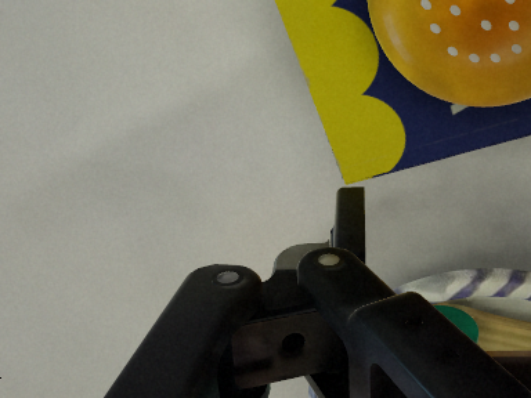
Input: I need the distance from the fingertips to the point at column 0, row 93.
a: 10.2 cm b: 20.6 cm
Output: b: 20.6 cm
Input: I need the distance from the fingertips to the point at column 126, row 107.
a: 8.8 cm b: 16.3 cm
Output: b: 16.3 cm
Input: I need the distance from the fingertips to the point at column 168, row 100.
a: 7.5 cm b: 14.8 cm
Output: b: 14.8 cm
